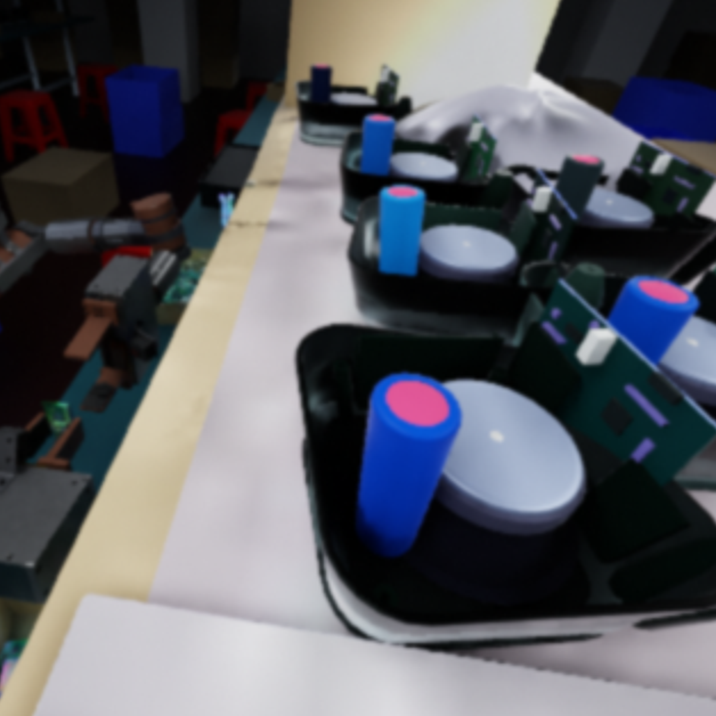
The distance from the camera to the black electronic component at pixel 329,128 comes out to 47.6 cm.
The distance from the black electronic component at pixel 329,128 to the point at 397,190 is 28.6 cm.
Measured from the camera, the point at 329,58 is 55.7 cm away.
The camera depth at the point at 395,543 is 15.2 cm.
In this image, the depth of the point at 484,140 is roughly 35.9 cm.
